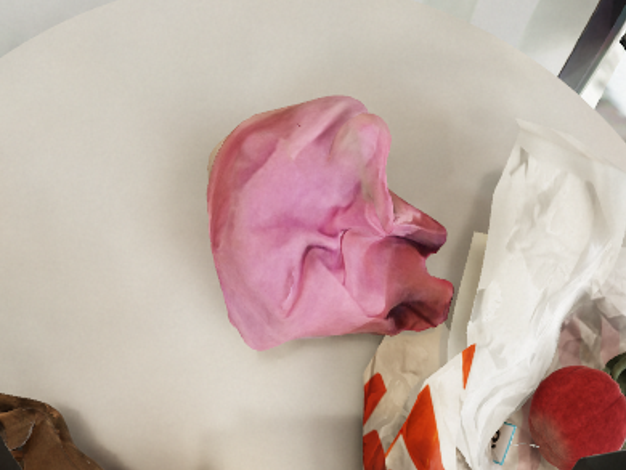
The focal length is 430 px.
Query: Work out how far the pink bag at (291,259) is from the camera's viewpoint. Give it in inches. No need to be exact. Spell it out.
Result: nine inches
Query: Depth-wise, point (305,433) or point (76,238): which comes first?
Result: point (305,433)
Query: how far away is point (156,249) from the pink bag at (291,259)
Give it in inches. No need to be exact. Spell it out.
Result: six inches
Query: Which has more distance from the camera: point (178,222) or point (135,372)?
Result: point (178,222)
Query: What distance separates point (24,74) from the camera? Give it in inches. No need to be exact. Spell it out.
Result: sixteen inches
